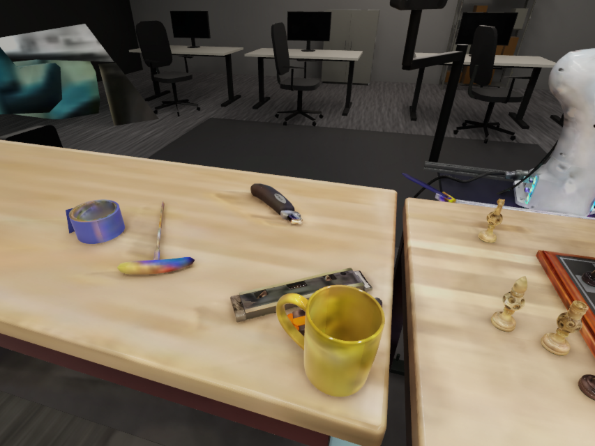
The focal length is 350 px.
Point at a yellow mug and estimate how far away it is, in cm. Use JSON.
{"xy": [329, 311], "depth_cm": 43.7}
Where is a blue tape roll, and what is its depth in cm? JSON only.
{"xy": [101, 227], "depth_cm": 64.9}
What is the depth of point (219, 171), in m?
0.947
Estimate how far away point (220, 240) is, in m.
0.673
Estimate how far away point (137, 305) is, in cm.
52.8
